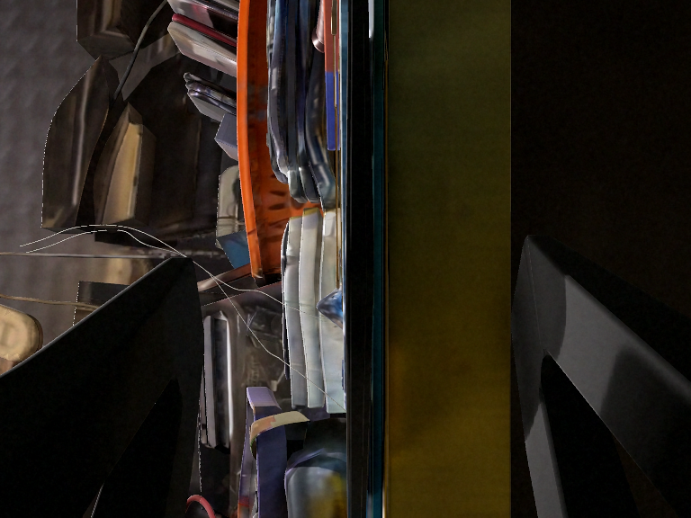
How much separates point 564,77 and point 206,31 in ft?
1.037

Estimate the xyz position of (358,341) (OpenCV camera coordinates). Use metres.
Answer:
(0.002, 0.010, 0.097)

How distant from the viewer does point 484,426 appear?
0.126 metres

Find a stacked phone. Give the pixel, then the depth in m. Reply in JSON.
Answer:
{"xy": [292, 156], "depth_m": 0.404}

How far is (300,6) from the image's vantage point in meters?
0.398

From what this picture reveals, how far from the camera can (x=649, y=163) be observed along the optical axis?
64.5 centimetres

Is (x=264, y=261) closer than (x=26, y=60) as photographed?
Yes

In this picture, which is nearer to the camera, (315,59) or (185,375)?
(185,375)

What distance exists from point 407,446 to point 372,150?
0.050 metres

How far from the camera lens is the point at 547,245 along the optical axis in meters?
0.084

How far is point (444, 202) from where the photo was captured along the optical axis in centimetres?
12.6

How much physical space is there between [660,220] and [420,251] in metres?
0.573

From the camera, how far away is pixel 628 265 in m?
0.638

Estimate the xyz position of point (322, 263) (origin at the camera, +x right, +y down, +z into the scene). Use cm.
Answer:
(-1.2, 0.2, 39.7)

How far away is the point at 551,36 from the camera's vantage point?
2.150 feet

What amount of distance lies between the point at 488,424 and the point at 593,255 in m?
0.546

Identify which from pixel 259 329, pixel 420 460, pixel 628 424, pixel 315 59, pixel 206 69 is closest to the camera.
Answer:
pixel 628 424

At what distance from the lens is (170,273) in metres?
0.084
